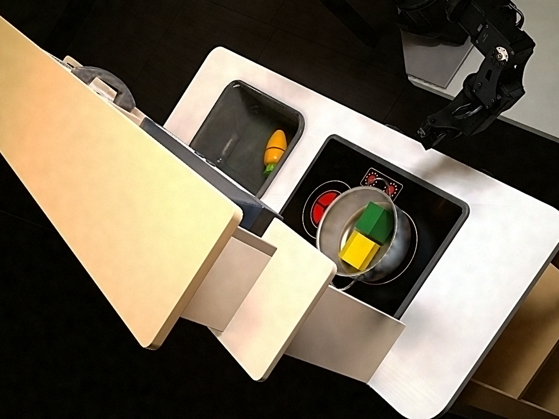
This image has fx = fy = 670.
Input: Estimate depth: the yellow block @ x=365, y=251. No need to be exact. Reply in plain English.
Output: In camera coordinates, the yellow block @ x=365, y=251 has a depth of 0.9 m.
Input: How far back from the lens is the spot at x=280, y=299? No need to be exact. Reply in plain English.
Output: Measured from the camera, the spot at x=280, y=299 is 0.6 m away.
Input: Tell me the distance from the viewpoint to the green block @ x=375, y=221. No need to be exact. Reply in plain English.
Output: Relative to the camera, the green block @ x=375, y=221 sits at a depth of 0.9 m.
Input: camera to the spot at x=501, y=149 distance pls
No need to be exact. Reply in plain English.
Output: The z-distance from the camera to the spot at x=501, y=149 is 1.5 m.
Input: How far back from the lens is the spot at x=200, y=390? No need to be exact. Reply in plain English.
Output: The range from the camera to the spot at x=200, y=390 is 1.8 m.
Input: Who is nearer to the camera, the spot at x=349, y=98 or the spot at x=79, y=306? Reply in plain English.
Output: The nearer to the camera, of the spot at x=349, y=98 and the spot at x=79, y=306, is the spot at x=349, y=98.
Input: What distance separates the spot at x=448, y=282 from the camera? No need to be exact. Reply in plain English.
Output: The depth of the spot at x=448, y=282 is 0.8 m.
